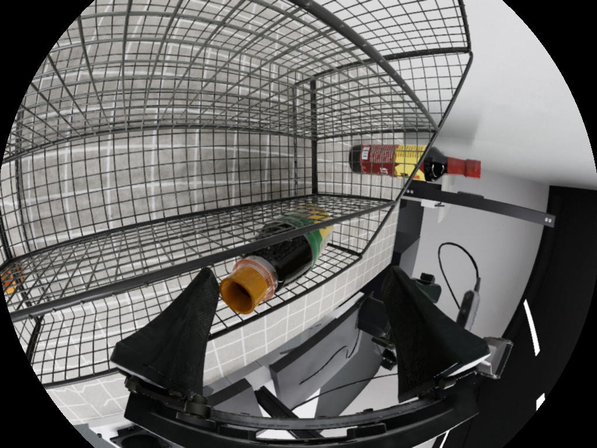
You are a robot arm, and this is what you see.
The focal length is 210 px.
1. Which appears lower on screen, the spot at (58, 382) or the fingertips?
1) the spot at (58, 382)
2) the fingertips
1
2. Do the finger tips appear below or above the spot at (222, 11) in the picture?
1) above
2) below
2
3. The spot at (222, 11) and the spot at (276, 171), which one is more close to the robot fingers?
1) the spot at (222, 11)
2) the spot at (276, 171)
2
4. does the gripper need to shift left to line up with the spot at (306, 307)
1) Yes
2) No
2
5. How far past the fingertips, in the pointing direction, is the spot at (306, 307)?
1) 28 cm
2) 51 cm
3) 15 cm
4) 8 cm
3
